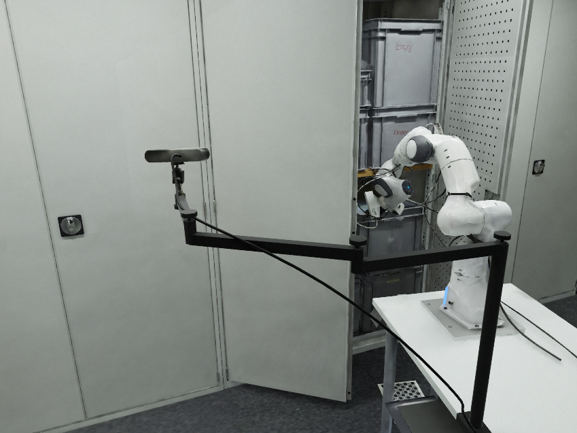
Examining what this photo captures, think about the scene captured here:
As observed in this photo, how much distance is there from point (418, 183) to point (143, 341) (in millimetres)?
1755

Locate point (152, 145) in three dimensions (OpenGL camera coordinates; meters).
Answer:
(-0.567, 0.298, -1.895)

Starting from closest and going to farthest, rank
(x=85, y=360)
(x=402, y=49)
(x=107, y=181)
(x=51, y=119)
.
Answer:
(x=51, y=119), (x=107, y=181), (x=85, y=360), (x=402, y=49)

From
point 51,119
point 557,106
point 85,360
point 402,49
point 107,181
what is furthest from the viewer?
point 557,106

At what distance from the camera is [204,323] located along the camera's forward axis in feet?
7.27

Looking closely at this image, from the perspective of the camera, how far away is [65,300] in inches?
76.71

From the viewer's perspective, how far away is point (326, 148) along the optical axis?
1.83m

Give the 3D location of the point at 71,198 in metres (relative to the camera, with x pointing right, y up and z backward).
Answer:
(-0.879, 0.074, -1.841)

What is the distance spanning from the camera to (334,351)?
2.11 metres

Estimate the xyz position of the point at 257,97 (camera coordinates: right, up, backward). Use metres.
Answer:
(-0.128, 0.489, -1.856)

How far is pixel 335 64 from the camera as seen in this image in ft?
5.66

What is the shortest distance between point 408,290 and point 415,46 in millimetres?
1384

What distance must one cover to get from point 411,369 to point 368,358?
9.63 inches

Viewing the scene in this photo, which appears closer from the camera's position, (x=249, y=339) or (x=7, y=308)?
(x=7, y=308)

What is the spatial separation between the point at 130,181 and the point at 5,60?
0.60m

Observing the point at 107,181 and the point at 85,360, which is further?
the point at 85,360

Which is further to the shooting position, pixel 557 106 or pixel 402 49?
pixel 557 106

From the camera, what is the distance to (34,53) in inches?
65.27

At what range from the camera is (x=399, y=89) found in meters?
2.30

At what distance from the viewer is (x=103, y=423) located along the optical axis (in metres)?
2.16

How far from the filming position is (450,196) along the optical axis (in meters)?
1.50

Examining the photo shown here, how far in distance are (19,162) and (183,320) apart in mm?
978

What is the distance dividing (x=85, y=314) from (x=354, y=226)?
123.5cm
